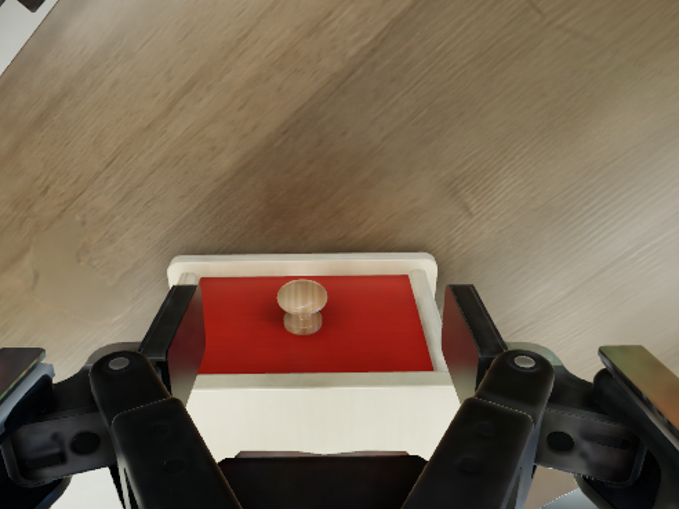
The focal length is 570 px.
The depth of pixel (501, 429) is 92 mm.
Looking at pixel (389, 233) and pixel (472, 380), the camera sits closer to pixel (472, 380).
The camera is separated from pixel (410, 2) by 255 mm.
Pixel (43, 123) has a depth from the camera of 275 mm.
Between pixel (290, 504) and pixel (69, 458), the more distant from the lens is pixel (69, 458).
The distance from pixel (410, 2) to pixel (389, 233) is 115 mm.
Measured point to point, pixel (501, 429) and pixel (472, 380) are 39 mm apart.
